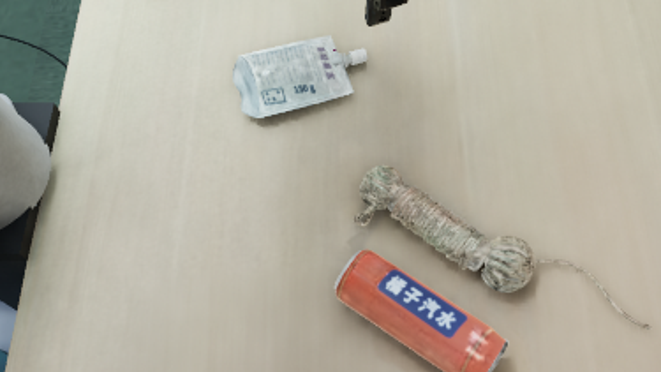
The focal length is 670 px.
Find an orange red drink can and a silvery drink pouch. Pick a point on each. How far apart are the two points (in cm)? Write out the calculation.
Orange red drink can: at (413, 304), depth ≈ 55.1 cm
Silvery drink pouch: at (275, 94), depth ≈ 68.5 cm
Offset in the image plane ≈ 22.4 cm
Depth offset = 68.5 - 55.1 = 13.4 cm
Total distance = sqrt(offset in the image plane^2 + depth offset^2) = sqrt(22.4^2 + 13.4^2) = 26.1 cm
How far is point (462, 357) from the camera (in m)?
0.534
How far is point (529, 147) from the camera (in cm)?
66.1
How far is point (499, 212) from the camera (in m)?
0.635
